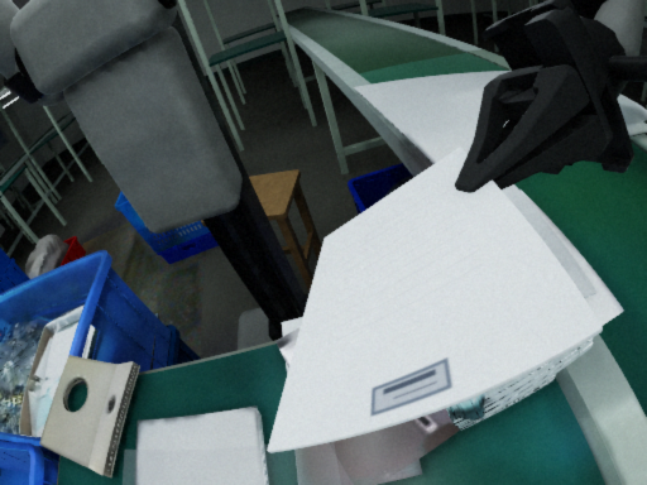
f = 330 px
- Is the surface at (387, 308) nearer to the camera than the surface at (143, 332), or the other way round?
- the surface at (387, 308)
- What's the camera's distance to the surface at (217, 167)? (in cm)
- 42.8 centimetres
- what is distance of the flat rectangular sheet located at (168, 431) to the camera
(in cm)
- 30.3 centimetres
